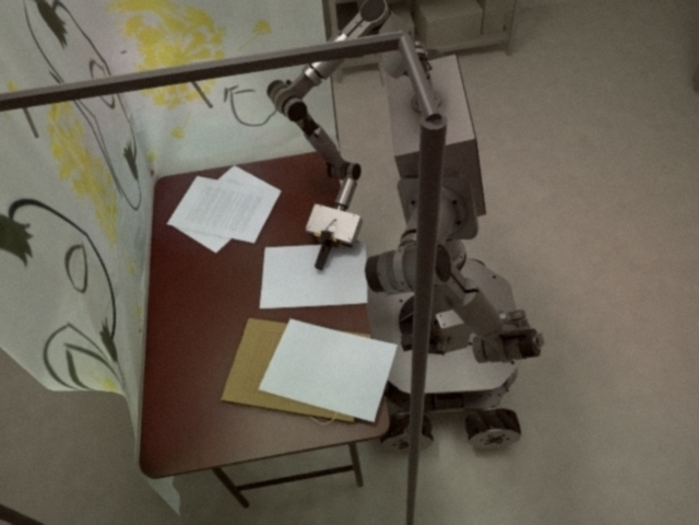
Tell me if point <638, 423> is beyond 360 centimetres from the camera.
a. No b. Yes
a.
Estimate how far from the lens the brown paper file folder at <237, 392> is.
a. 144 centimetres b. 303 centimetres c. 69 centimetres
a.
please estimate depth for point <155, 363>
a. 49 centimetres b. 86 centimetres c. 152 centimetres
c.
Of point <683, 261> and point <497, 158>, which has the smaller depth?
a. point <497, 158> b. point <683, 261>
b.
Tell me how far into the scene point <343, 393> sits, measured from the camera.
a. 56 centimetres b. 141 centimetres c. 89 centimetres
b.
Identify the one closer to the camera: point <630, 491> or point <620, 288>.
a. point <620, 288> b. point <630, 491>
b.
